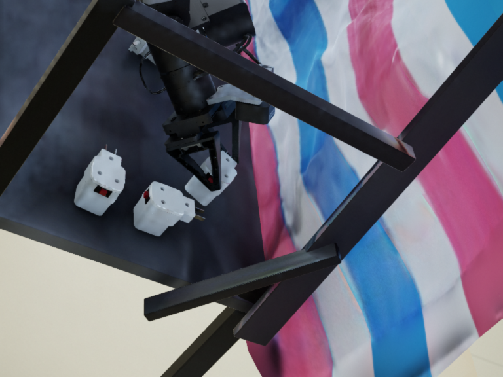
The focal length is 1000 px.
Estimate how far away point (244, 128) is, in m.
1.470
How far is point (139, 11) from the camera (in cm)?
87.2
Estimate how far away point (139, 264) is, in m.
1.145
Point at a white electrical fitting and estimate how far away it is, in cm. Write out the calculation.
Location: (157, 210)
Opposite edges: (154, 235), (182, 193)
Span in pixels = √((182 − 154)² + (235 − 193)²) = 50 px
True span ≈ 5.9 cm
Distance from the camera = focal length × true span / span in pixels = 1000 × 5.9 / 50 = 118.0 cm
